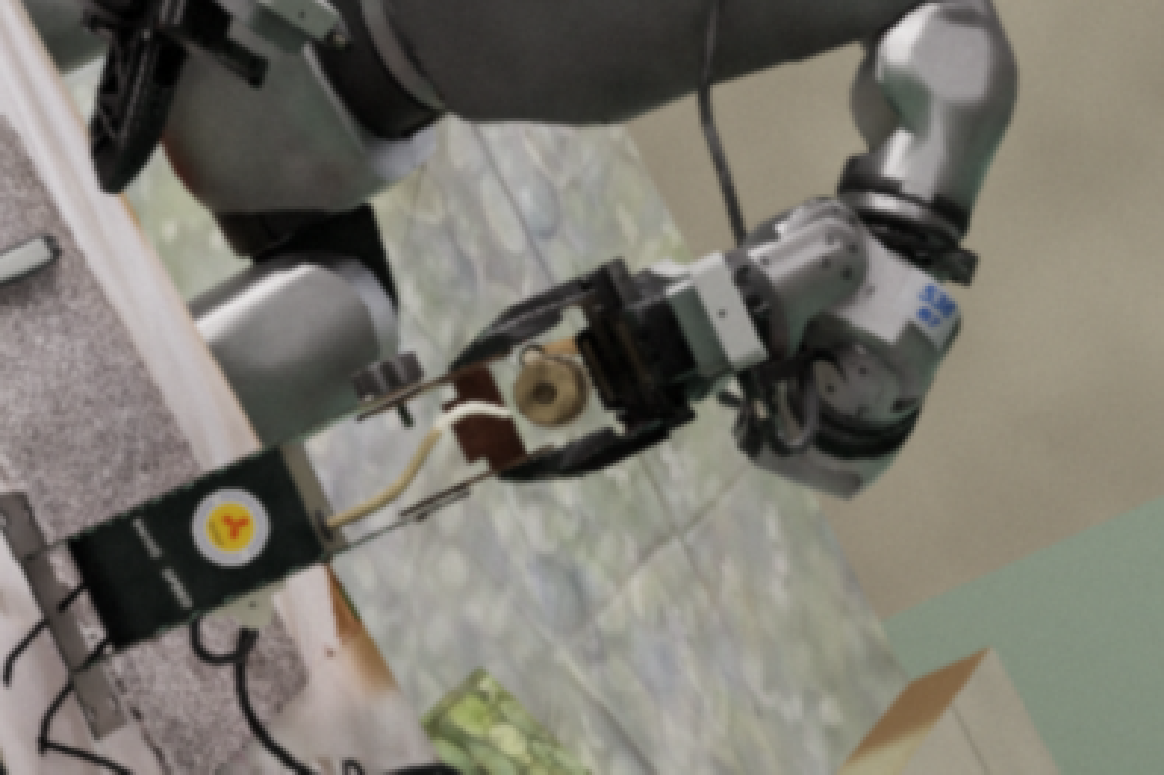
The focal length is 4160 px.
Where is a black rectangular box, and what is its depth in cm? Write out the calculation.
Position in the image: (231, 528)
Edge pixels: (44, 616), (506, 409)
Size in pixels = √((506 - 44)² + (616 - 409)²) = 506 px
Actual size ≈ 22.3 cm
Distance from the camera = focal length × actual size / size in pixels = 4160 × 22.3 / 506 = 183.3 cm
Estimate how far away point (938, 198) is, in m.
2.015
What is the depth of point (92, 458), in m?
1.944
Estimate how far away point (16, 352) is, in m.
1.926
